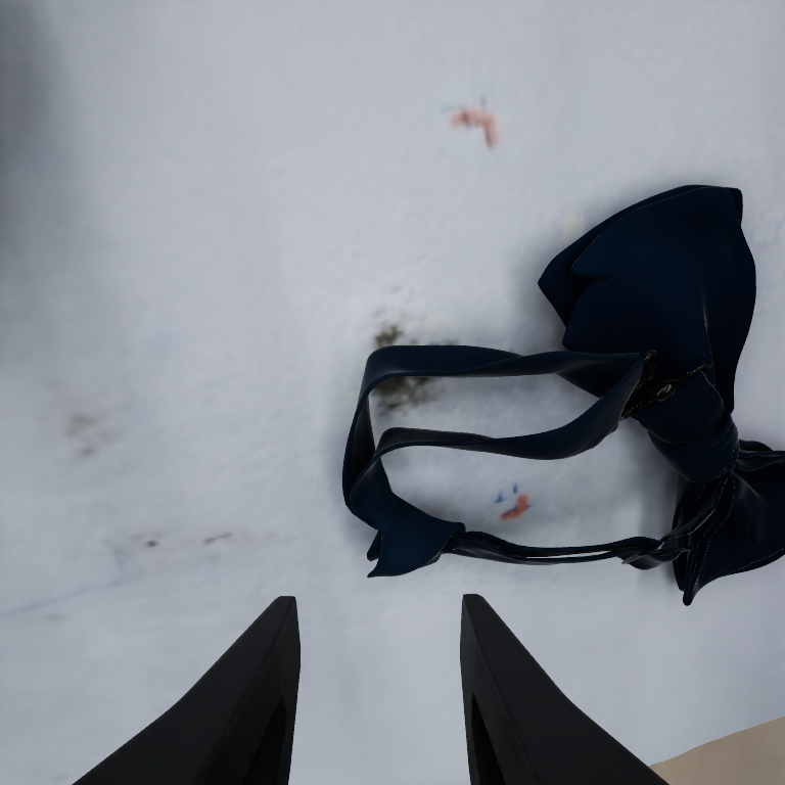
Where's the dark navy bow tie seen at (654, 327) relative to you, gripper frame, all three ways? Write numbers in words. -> right six centimetres, up four centimetres and forward five centimetres
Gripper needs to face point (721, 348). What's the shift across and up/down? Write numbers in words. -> right eight centimetres and up three centimetres
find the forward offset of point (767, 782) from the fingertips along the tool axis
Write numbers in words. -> eleven centimetres
